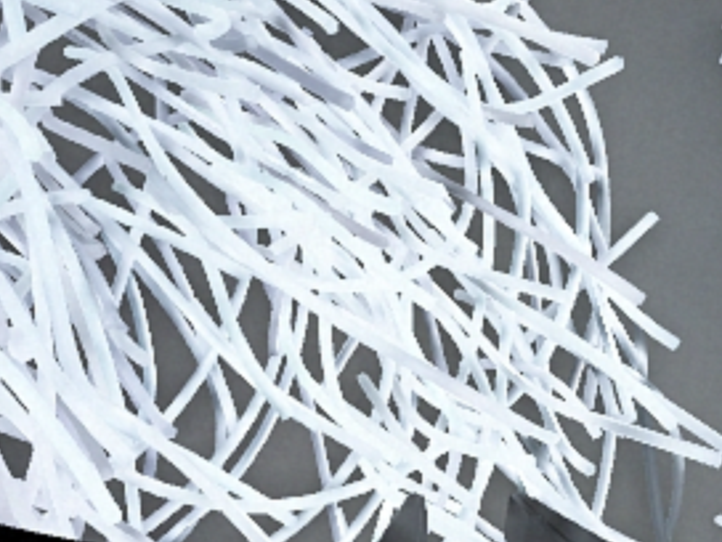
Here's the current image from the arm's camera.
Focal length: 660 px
The z-distance from the camera to the spot at (617, 330) is 10.2 in.
In camera coordinates, the spot at (460, 540) has a depth of 7.8 in.
Between the spot at (465, 439) and the spot at (463, 115), the one that lies farther from the camera is the spot at (463, 115).
In the real scene, the spot at (463, 115) and the spot at (155, 70) are separated by 4.3 in, point to point.
Looking through the camera, the spot at (155, 70) is about 8.5 in away.
Relative to the camera, the spot at (433, 11) sits at a depth of 8.8 in.
The estimated distance from the spot at (617, 330) to the spot at (433, 11) is 5.4 in.
The camera sees the spot at (65, 240) at a depth of 8.9 in.
